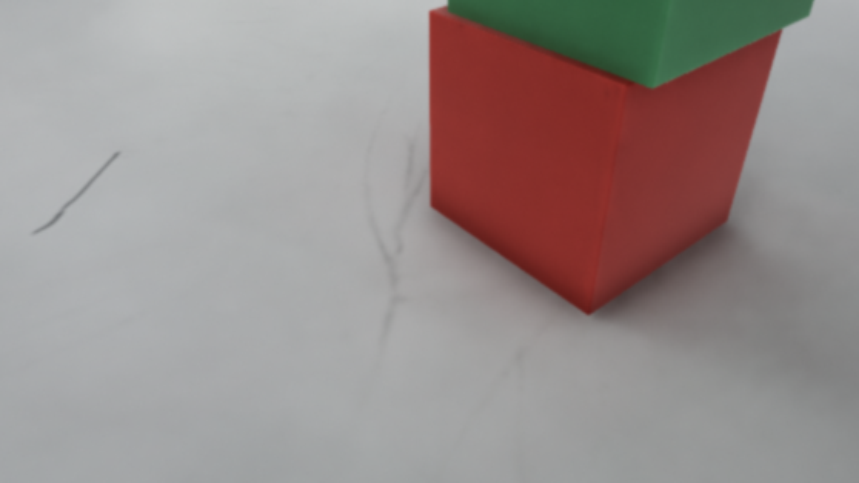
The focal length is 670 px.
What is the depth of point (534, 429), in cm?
11.2
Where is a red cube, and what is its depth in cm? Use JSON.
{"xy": [518, 126], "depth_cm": 13.1}
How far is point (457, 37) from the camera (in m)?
0.14
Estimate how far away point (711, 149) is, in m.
0.14
